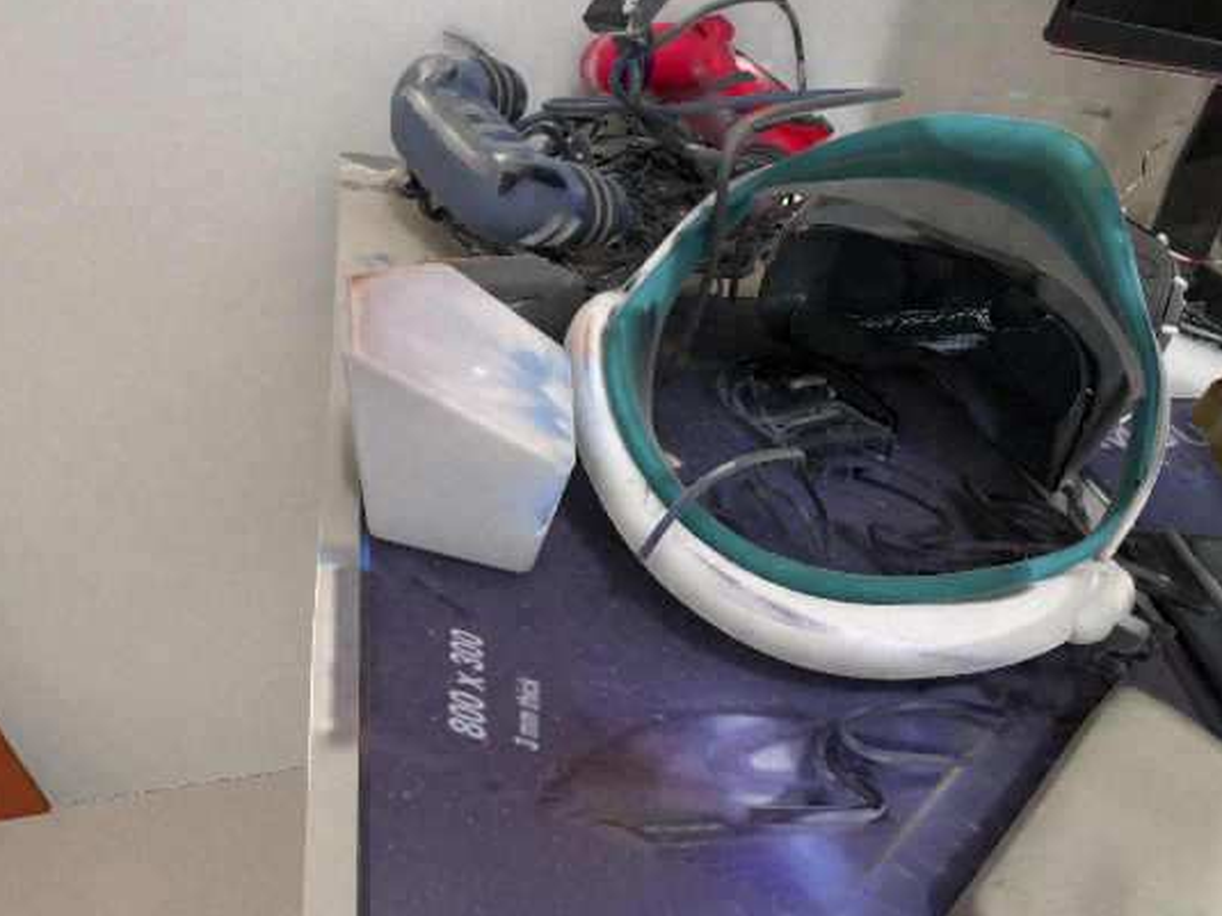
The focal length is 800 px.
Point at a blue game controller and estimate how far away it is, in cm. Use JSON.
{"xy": [496, 174], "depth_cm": 38.2}
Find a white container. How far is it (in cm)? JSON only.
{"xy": [496, 432], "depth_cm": 24.2}
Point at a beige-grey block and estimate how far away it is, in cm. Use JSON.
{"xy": [1106, 853], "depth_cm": 22.5}
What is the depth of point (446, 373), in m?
0.241
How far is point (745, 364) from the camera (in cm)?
41.6
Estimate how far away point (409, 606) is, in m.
0.268
